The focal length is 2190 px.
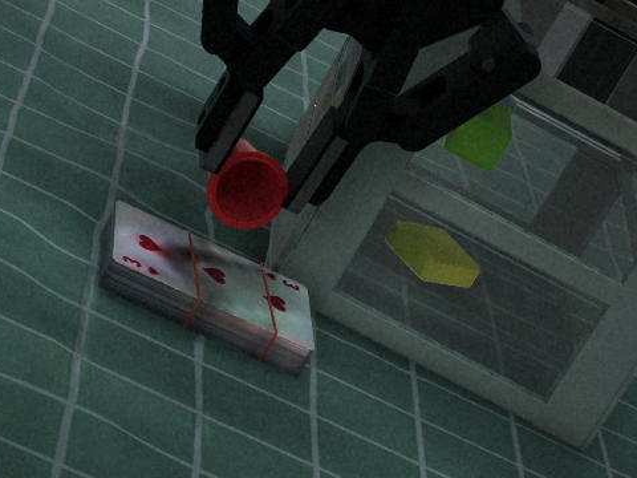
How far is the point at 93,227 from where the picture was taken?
2.784ft

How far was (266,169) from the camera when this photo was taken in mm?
819

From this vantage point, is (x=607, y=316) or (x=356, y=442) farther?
(x=607, y=316)

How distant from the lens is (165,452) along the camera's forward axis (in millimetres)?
723

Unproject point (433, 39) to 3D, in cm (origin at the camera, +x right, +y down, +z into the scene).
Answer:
(4.0, -7.0, 77.0)

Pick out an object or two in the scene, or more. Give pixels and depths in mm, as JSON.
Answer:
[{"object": "small red cup", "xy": [240, 199], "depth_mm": 822}]

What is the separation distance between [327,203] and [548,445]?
0.134 metres

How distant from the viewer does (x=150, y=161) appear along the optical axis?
0.926 metres

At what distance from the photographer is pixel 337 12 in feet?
2.503

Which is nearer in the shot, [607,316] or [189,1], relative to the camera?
[607,316]

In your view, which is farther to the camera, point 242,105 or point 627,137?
point 627,137

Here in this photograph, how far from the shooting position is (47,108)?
36.35 inches

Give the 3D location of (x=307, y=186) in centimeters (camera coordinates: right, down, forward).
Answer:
(-0.4, -1.9, 79.9)

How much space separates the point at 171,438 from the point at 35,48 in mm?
299

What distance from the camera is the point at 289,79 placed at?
113.4 cm

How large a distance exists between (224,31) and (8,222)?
11.2cm

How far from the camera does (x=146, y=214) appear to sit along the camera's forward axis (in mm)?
851

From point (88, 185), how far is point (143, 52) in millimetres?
194
